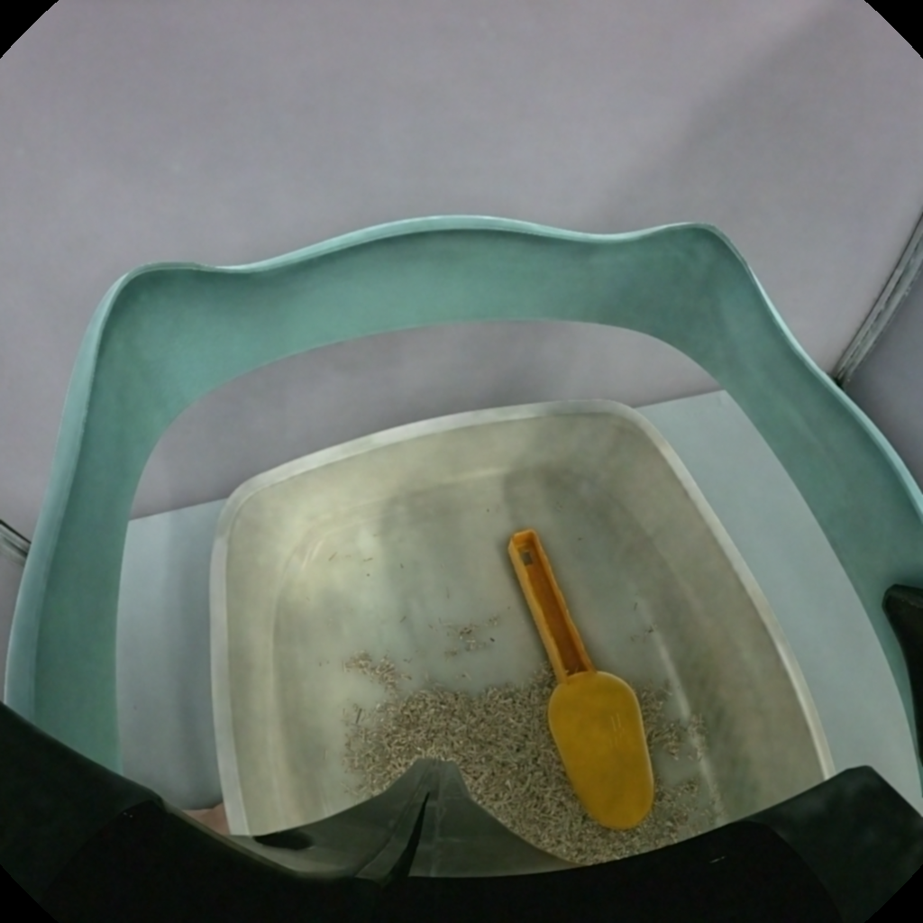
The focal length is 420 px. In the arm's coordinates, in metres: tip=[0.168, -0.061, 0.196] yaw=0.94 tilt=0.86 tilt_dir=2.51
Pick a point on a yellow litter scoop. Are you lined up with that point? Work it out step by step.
Yellow litter scoop: at (611, 721)
Where the gripper would land if lowered vertically: (449, 737)
Offset right in the picture ≈ 0.097 m
Offset up in the picture ≈ 0.005 m
Picture right, in the arm's axes = (cos(yaw), sin(yaw)) = (cos(0.94), sin(0.94)) = (0.590, 0.808)
Picture up, in the arm's axes = (-sin(yaw), cos(yaw)) = (-0.808, 0.590)
Move = offset right · picture right + offset up · picture up = 0.097 · (0.590, 0.808) + 0.005 · (-0.808, 0.590) = (0.053, 0.081) m
Goal = tip + move = (0.168, -0.061) + (0.053, 0.081) = (0.221, 0.020) m
Length of the move = √(0.053² + 0.081²) = 0.097 m
Lined up (within 0.02 m)? 0.097 ≥ 0.02, so no
